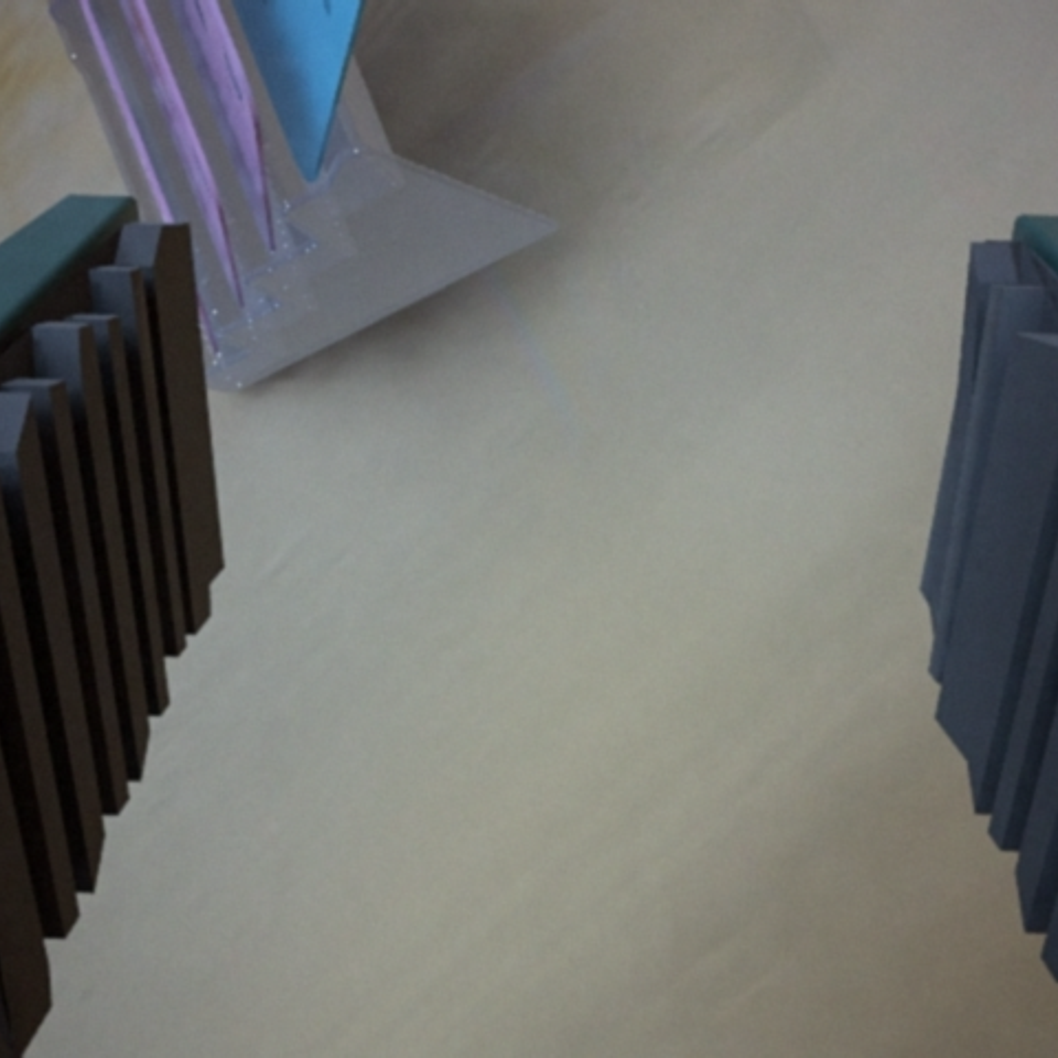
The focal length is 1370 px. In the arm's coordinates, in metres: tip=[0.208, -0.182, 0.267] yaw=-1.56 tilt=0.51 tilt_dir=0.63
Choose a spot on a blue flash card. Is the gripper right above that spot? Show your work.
Blue flash card: pixel (300, 93)
Where the gripper would land: (891, 408)
Gap right in the picture: about -0.094 m
Gap up in the picture: about 0.052 m
Picture right, in the arm's axes = (cos(yaw), sin(yaw)) = (cos(-1.56), sin(-1.56)) = (0.011, -1.000)
Picture up, in the arm's axes = (-sin(yaw), cos(yaw)) = (1.000, 0.011)
Move = gap right * picture right + gap up * picture up = -0.094 * (0.011, -1.000) + 0.052 * (1.000, 0.011) = (0.051, 0.095) m
New position = tip + move = (0.208, -0.182) + (0.051, 0.095) = (0.259, -0.087) m
Distance to move = sqrt(0.051^2 + 0.095^2) = 0.108 m
Lined up (within 0.02 m)? 0.108 >= 0.02, so no
